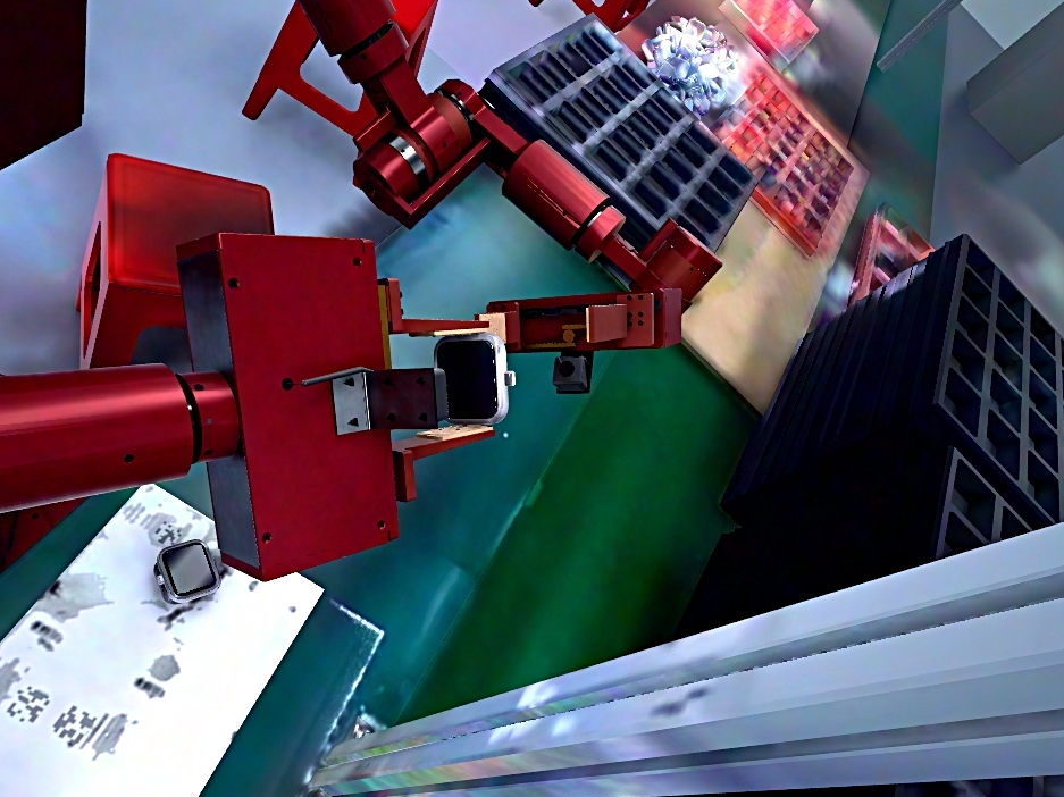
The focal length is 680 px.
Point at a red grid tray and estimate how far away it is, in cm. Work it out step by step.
Pixel: (769, 148)
Edge pixels: (729, 107), (831, 215)
Apparent size = sqrt((831 - 729)^2 + (215 - 107)^2) = 149 px
Physical size ≈ 34.2 cm
Depth = focal length * physical size / apparent size = 680 * 34.2 / 149 = 156.1 cm
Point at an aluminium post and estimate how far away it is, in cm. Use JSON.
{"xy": [751, 710], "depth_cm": 21.4}
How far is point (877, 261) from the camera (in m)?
1.554
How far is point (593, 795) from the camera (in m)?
0.315
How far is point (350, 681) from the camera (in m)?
0.653
